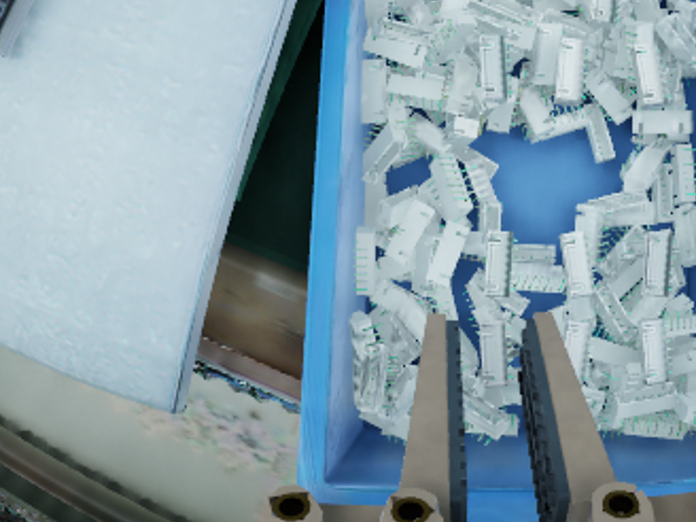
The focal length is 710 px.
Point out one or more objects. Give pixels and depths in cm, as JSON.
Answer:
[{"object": "white foam sheet", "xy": [73, 183], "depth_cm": 17.8}]

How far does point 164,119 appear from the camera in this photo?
0.175 m

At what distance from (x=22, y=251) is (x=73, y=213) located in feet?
0.063

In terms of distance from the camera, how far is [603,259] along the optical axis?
8.74 inches

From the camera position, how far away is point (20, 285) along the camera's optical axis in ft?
0.587

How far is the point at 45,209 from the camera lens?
17.8 centimetres

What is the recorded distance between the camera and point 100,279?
0.176 m

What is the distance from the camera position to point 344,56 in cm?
18.7

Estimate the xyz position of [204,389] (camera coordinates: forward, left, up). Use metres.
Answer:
(0.370, 0.077, -0.069)

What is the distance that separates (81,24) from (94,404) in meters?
0.256

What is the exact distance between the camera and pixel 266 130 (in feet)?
0.815

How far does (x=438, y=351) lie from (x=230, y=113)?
0.256ft

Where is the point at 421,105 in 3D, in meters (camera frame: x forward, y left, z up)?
(0.216, -0.023, 0.049)

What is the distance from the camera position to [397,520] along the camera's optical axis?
0.103 m
